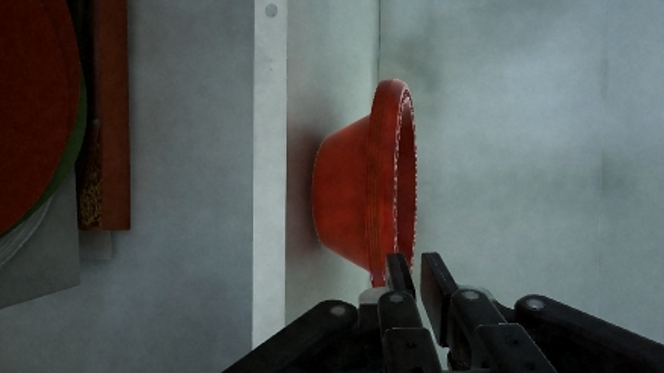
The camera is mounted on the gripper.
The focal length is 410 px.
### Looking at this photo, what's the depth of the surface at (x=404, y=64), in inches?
approx. 19.6 in

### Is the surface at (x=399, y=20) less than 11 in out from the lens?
no

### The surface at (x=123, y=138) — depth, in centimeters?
approx. 60.2 cm

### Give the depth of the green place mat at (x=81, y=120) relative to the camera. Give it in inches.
approx. 22.3 in

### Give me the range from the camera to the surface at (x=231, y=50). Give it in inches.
approx. 22.5 in

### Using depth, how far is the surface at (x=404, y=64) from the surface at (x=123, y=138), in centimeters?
approx. 39.9 cm

